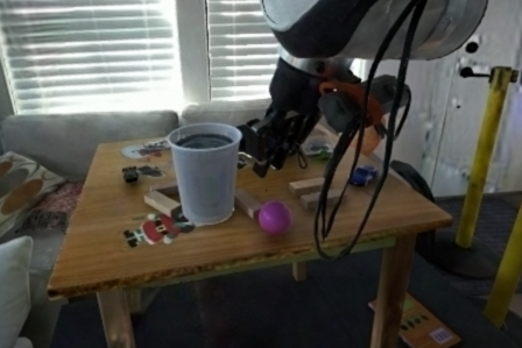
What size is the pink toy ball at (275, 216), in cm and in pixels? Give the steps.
Real span ≈ 4.8 cm
Opposite edges: (268, 202), (283, 232)
Span in the image = √((283 - 268)² + (232 - 202)²) = 34 px
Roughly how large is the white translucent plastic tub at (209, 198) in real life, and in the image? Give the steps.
Real span ≈ 16.9 cm
Opposite edges: (204, 123), (204, 224)
Span in the image = 224 - 123 = 101 px
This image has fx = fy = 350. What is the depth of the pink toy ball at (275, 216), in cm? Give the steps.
Distance from the camera = focal length · real span / span in the image = 350 · 4.8 / 34 = 49.4 cm
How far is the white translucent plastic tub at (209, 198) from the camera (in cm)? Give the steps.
Distance from the camera = focal length · real span / span in the image = 350 · 16.9 / 101 = 58.6 cm
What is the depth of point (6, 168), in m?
1.521
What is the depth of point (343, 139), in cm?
32.0
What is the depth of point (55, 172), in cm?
169.2
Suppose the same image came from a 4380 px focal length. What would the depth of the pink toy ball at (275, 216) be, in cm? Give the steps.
Distance from the camera = focal length · real span / span in the image = 4380 · 4.8 / 34 = 618.4 cm
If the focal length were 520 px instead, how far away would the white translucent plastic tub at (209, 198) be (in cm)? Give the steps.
Distance from the camera = focal length · real span / span in the image = 520 · 16.9 / 101 = 87.0 cm
